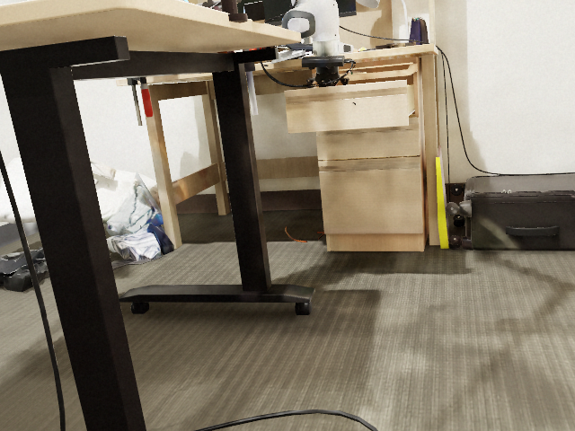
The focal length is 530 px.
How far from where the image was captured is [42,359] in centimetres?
152.4

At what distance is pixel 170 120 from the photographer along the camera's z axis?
2.999 m

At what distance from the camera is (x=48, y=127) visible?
0.749m

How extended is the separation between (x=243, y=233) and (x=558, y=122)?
5.602 ft

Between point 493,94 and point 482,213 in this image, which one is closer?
point 482,213

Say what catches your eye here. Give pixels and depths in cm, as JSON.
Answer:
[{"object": "cabinet drawer", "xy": [389, 108], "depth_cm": 160.4}, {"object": "black suitcase", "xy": [526, 215], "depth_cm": 186.9}, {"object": "yellow slab", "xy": [442, 208], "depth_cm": 200.2}]

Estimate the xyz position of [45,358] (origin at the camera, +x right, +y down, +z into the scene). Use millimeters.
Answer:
(-687, 407, 1527)

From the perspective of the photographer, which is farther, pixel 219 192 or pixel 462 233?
pixel 219 192

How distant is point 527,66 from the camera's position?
7.884 feet

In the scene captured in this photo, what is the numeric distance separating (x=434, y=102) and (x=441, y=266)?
603 millimetres

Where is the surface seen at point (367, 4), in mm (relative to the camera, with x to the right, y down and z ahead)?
(368, -968, 2410)

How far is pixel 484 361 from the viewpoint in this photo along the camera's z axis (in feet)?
4.093

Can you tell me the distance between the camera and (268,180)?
2.926 m

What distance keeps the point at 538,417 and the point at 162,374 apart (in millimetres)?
882

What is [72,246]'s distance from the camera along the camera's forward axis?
0.796 m

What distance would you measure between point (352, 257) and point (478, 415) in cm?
103.8

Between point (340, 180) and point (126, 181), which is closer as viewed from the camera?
point (340, 180)

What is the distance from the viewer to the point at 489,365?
48.31 inches
